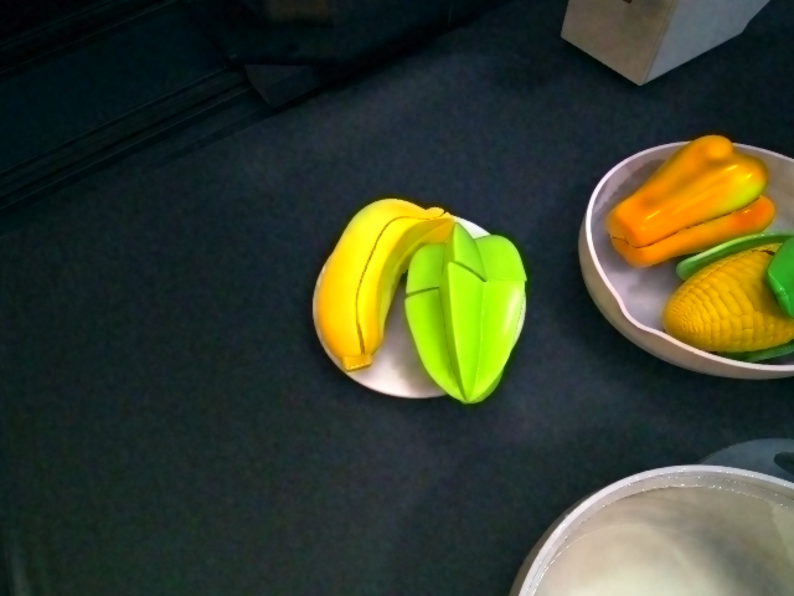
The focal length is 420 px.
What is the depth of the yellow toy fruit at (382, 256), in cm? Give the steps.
True span ≈ 7.6 cm
Opposite edges: (327, 347), (414, 204)
Span in the image = sqrt((414 - 327)^2 + (347 - 204)^2) = 167 px
Depth = focal length * true span / span in the image = 420 * 7.6 / 167 = 19.1 cm
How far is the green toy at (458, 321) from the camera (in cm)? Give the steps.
True span ≈ 4.4 cm
Opposite edges: (442, 388), (471, 272)
Span in the image = sqrt((471 - 442)^2 + (388 - 272)^2) = 120 px
Depth = focal length * true span / span in the image = 420 * 4.4 / 120 = 15.4 cm
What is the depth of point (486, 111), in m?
0.277
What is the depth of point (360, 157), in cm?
26.8
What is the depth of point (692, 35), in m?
0.253
